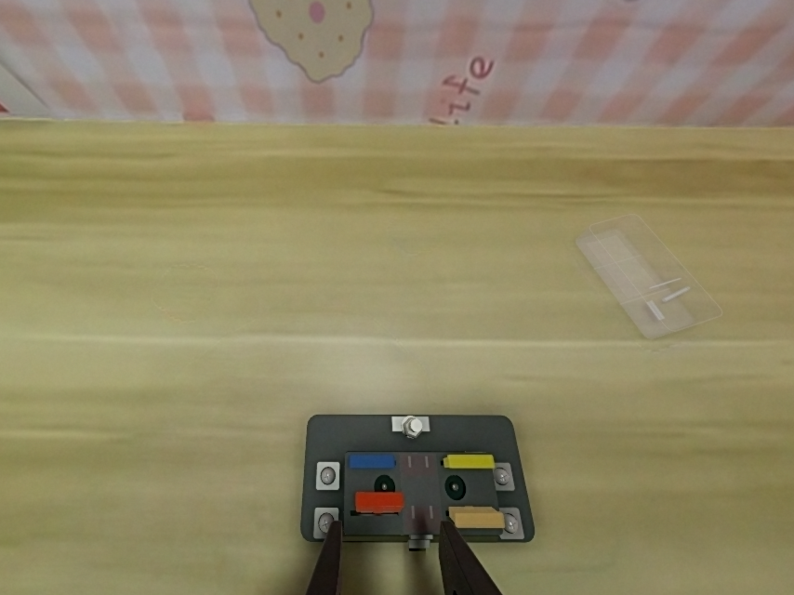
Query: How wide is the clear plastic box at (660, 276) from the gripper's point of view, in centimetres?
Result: 4.3 cm.
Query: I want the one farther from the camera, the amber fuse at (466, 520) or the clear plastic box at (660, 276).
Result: The clear plastic box.
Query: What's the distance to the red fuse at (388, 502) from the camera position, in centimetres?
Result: 12.1 cm.
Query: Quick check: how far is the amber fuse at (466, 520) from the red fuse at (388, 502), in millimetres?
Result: 29 mm.
